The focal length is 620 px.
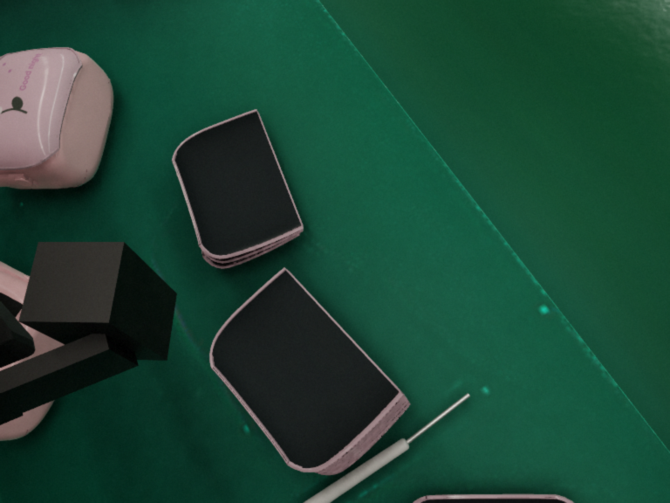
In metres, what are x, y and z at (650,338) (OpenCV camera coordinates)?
(0.185, 0.051, 0.361)

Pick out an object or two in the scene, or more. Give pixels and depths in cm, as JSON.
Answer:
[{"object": "white rod", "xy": [391, 451], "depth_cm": 36.8}]

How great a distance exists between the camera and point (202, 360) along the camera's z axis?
1.396ft

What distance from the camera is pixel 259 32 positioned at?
49.5 cm

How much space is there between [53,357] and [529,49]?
0.38 meters

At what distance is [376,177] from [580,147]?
0.14 metres

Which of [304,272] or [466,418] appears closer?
[466,418]

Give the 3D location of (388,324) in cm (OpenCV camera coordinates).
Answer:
(3.5, 4.7, 39.8)

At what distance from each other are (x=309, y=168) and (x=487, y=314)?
0.16 metres

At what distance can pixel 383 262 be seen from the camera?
411 millimetres

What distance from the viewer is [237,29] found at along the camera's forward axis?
1.647 feet

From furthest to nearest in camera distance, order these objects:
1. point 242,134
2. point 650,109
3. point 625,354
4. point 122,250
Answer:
point 242,134 → point 650,109 → point 625,354 → point 122,250

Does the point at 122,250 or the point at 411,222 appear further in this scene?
the point at 411,222

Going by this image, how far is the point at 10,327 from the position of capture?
0.23 m

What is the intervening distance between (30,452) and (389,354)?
268 mm

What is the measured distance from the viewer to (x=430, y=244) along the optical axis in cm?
40.6

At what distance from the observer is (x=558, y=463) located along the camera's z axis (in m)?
0.35

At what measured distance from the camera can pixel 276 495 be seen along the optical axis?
38.6cm
